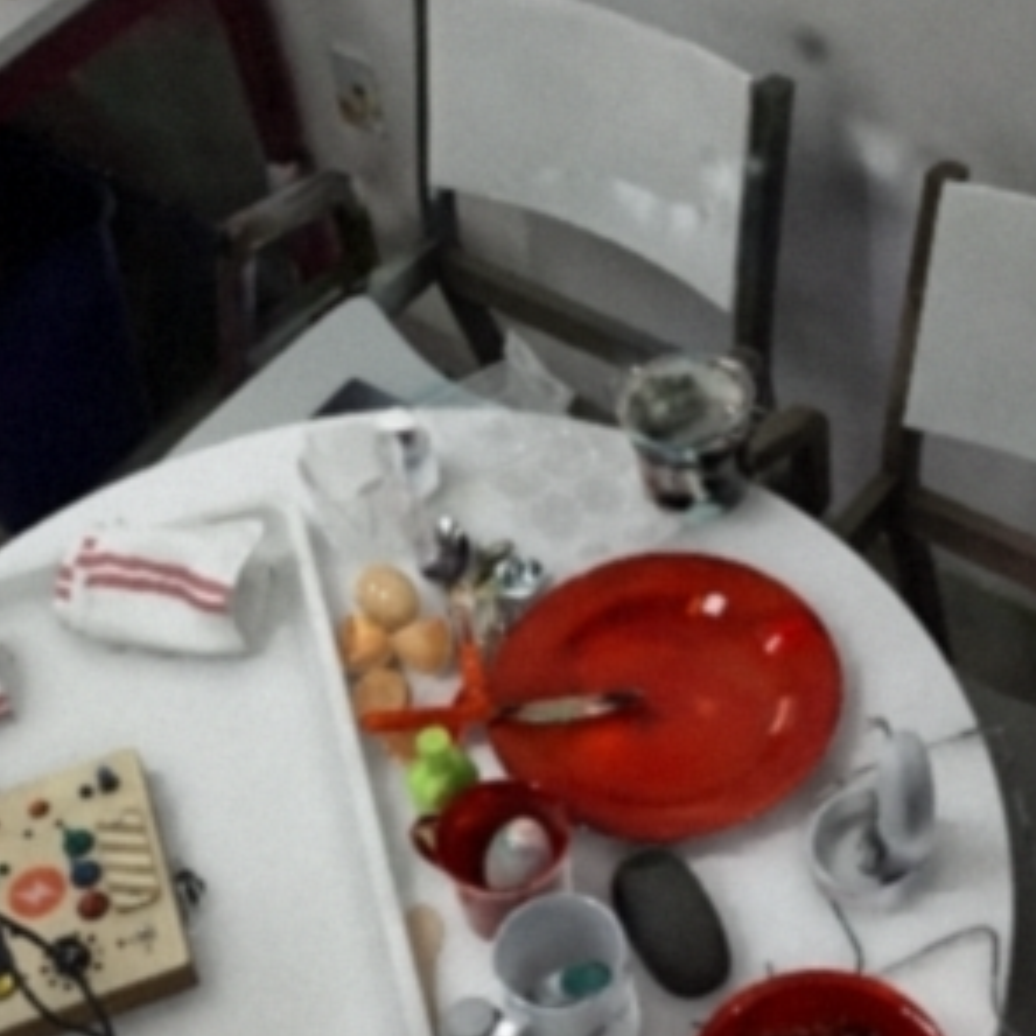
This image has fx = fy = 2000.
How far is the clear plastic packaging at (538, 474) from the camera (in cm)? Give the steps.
Physical size ≈ 8.5 cm
Edges: (504, 504), (587, 434)
Apparent size = √((587 − 504)² + (504 − 434)²) = 109 px
Depth = focal length × physical size ÷ apparent size = 2000 × 8.5 ÷ 109 = 156.0 cm
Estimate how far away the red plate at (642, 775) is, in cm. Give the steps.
Physical size ≈ 25.8 cm
Edges: (483, 696), (843, 696)
Apparent size = 843 − 483 = 360 px
Depth = focal length × physical size ÷ apparent size = 2000 × 25.8 ÷ 360 = 143.3 cm
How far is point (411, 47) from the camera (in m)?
2.309
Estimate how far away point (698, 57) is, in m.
1.866
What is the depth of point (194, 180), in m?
2.859
